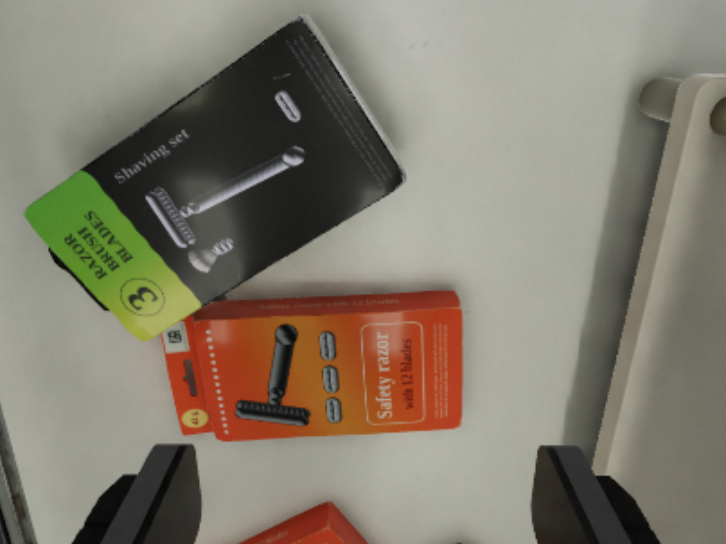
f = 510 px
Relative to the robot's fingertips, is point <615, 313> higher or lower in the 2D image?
higher

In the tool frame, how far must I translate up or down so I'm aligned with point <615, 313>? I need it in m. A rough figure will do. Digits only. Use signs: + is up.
-0.10

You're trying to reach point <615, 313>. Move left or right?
right

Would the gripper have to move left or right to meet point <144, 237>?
left

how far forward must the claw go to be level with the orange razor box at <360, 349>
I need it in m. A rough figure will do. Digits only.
0.21

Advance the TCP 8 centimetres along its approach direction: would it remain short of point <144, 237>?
yes

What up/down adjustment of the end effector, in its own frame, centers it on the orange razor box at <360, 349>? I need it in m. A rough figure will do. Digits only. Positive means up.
-0.11

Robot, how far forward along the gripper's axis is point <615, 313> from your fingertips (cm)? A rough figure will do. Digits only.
24

